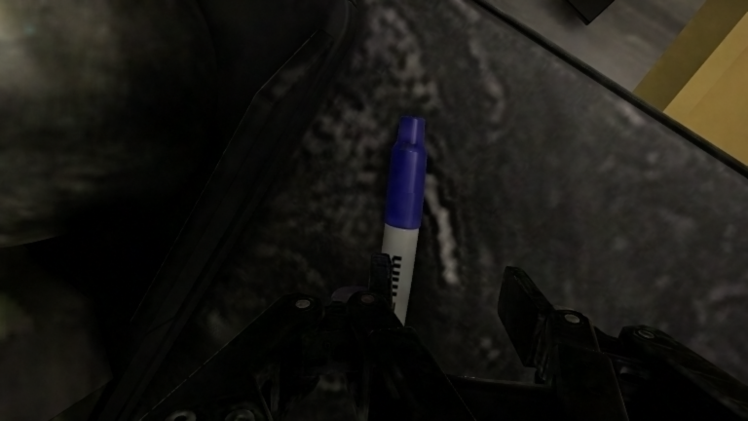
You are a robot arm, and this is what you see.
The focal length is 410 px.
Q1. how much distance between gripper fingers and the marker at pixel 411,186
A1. 0.062 meters

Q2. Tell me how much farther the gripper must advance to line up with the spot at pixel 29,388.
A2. 0.010 meters

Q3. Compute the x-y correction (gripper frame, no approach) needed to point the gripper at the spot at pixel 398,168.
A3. left: 0.018 meters / up: 0.036 meters

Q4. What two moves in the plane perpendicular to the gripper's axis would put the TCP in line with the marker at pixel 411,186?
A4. left: 0.011 meters / up: 0.027 meters

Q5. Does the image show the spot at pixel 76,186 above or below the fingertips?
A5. above

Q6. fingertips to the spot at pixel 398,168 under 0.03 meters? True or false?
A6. false

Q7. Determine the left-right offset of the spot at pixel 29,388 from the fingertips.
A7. left: 0.203 meters

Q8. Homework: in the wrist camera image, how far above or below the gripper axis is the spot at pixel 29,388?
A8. down: 0.069 meters

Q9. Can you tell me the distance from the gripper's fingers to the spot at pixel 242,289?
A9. 0.157 meters

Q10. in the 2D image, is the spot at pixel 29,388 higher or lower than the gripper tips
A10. lower

